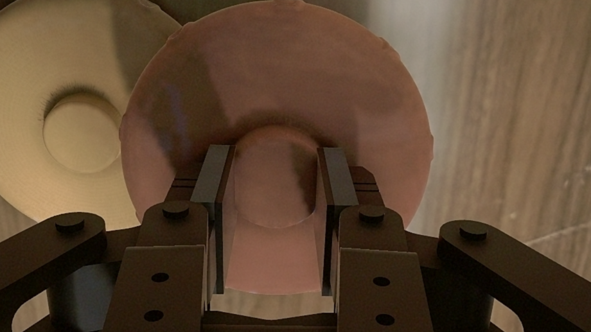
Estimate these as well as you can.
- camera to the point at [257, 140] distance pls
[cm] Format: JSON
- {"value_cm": 14.9}
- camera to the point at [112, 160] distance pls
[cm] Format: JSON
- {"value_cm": 20.5}
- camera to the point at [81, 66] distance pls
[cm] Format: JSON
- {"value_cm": 20.1}
